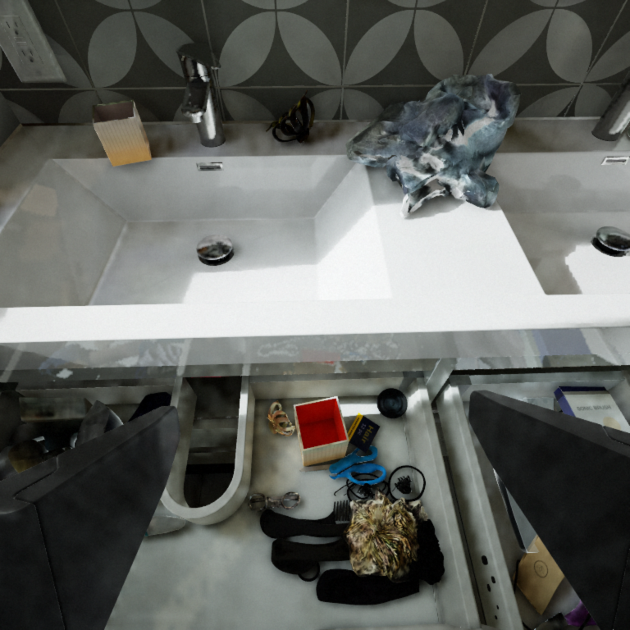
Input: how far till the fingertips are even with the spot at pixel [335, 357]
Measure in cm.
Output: 35.8
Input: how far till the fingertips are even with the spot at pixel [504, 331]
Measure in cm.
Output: 32.0
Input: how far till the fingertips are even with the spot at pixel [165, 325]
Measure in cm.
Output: 34.0
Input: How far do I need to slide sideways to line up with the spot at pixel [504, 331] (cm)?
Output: right 24.4
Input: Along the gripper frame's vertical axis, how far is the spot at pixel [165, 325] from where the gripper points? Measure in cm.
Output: down 6.1
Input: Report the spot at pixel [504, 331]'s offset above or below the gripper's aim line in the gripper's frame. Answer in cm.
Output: down 6.9
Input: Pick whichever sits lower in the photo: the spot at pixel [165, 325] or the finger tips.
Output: the finger tips
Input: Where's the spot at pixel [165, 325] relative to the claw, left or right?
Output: left
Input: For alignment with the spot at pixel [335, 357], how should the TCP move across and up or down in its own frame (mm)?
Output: right 43; down 112
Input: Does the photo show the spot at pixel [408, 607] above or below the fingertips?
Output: below
